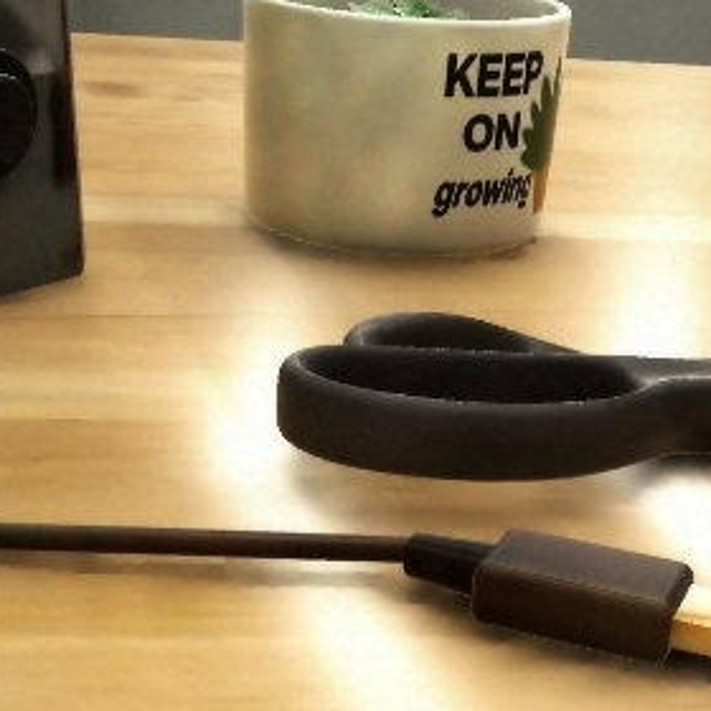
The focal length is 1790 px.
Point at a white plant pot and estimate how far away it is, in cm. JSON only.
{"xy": [407, 156], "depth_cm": 41.2}
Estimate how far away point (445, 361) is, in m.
0.302
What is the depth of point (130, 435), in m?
0.305
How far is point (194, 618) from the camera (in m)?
0.244
